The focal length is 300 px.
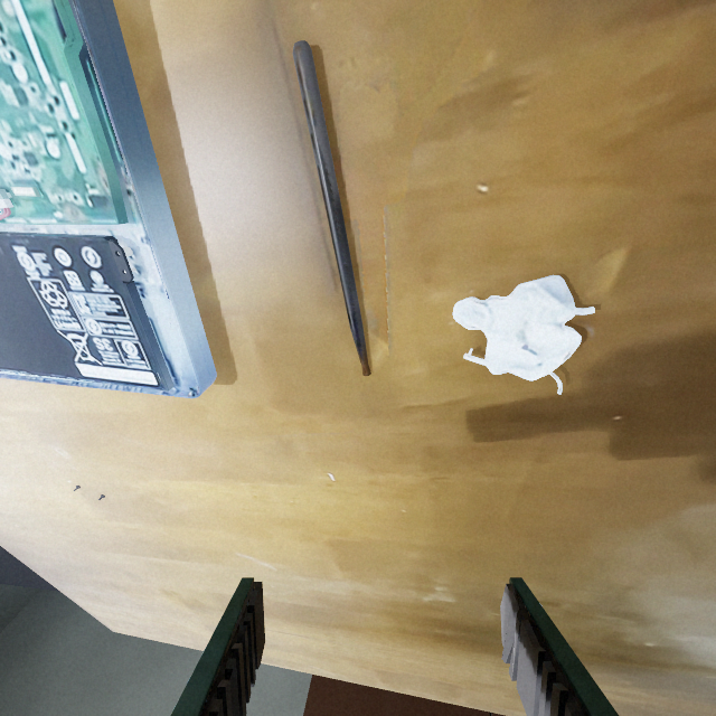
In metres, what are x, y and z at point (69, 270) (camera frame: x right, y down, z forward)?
(-0.145, -0.044, 0.152)

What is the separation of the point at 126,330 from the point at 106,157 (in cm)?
8.3

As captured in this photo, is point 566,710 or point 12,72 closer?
point 566,710

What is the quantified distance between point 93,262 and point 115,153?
2.06 inches

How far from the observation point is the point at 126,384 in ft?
0.617

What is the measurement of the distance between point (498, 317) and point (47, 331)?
0.825 feet

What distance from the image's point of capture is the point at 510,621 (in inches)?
3.75

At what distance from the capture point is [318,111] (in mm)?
115

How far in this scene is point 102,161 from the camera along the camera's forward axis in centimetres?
12.2

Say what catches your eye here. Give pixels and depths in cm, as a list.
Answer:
- white crumpled cloth (537, 345): 14.0 cm
- long thin dark rod (330, 195): 12.8 cm
- black battery (53, 307): 16.7 cm

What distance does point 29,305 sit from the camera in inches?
6.67

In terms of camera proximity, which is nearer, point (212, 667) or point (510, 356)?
point (212, 667)

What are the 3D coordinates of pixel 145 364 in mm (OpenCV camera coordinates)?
(-124, 4, 176)

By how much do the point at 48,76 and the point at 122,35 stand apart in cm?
3.2

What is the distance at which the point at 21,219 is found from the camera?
0.468 feet

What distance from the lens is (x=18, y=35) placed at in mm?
106

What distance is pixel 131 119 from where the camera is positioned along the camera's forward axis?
0.123m
